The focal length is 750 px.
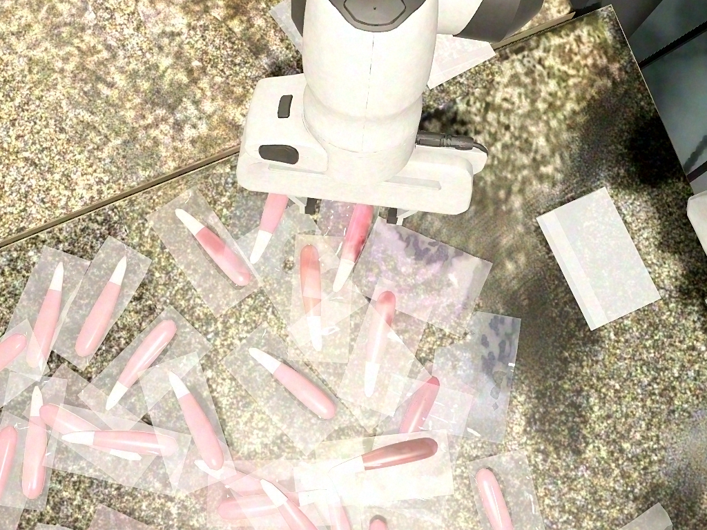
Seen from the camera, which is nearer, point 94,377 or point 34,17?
point 94,377

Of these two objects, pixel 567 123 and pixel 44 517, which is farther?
pixel 567 123

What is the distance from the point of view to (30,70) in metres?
0.738

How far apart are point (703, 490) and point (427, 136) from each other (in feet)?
1.395

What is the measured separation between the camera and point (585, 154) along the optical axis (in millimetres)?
737

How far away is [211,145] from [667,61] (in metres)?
1.176

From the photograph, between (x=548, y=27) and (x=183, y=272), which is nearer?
(x=183, y=272)

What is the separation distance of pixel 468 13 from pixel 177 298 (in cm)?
37.3

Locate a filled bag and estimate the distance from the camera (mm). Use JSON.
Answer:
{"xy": [204, 236], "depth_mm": 700}

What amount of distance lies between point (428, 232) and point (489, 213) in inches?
2.45

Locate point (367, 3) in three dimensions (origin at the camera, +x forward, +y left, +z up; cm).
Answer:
(42.9, -0.8, 15.1)

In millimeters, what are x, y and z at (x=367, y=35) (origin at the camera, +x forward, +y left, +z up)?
(435, -8, 134)

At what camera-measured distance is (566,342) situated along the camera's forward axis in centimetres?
71.1

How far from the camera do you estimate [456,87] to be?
74.4cm

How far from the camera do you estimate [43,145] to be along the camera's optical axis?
0.728 meters

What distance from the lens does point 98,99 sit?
0.736m

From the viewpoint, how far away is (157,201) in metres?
0.722

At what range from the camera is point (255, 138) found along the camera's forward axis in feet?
1.838
